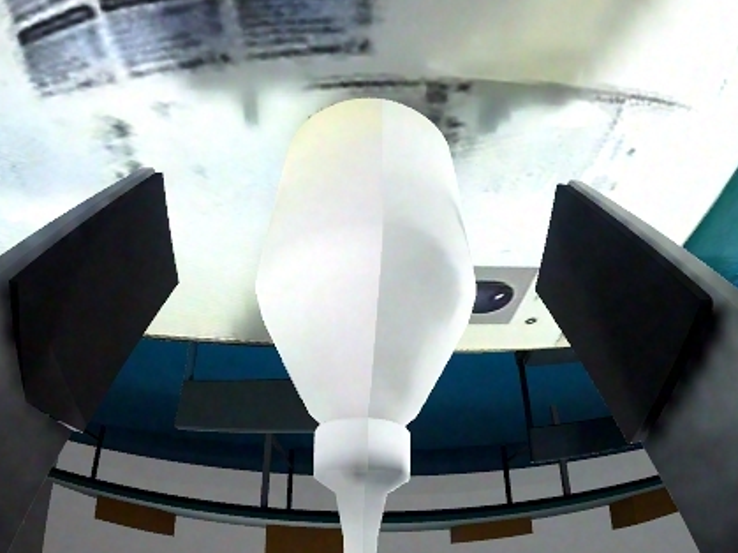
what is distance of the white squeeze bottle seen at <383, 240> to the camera 11.6 centimetres
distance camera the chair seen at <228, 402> 69.5 centimetres
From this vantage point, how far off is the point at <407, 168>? 13.6 centimetres
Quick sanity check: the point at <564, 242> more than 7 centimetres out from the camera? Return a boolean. True
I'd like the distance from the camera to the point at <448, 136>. 18.3 centimetres
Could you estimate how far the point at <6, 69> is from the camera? 13.6 centimetres
